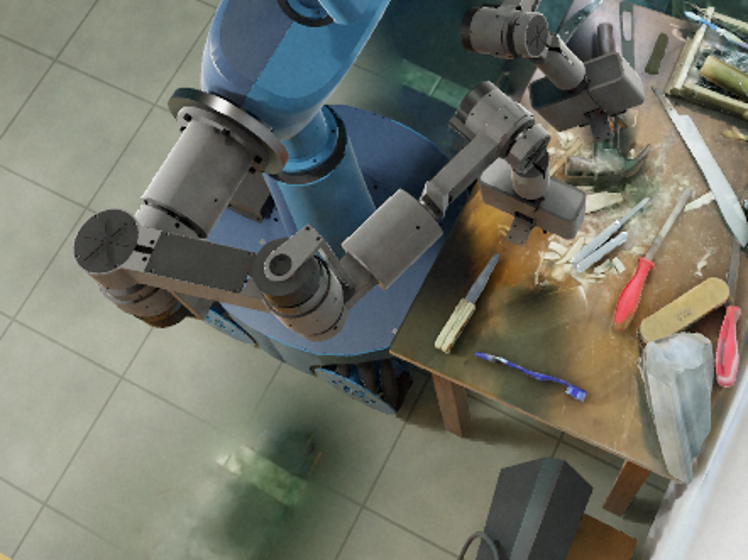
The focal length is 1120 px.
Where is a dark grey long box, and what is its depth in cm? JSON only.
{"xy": [544, 530], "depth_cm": 180.6}
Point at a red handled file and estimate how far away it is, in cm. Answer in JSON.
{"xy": [625, 317], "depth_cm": 162.3}
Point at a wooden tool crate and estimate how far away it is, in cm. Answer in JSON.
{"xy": [720, 97], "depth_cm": 173.6}
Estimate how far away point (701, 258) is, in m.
1.669
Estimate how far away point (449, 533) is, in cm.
223.6
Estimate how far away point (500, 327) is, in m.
1.657
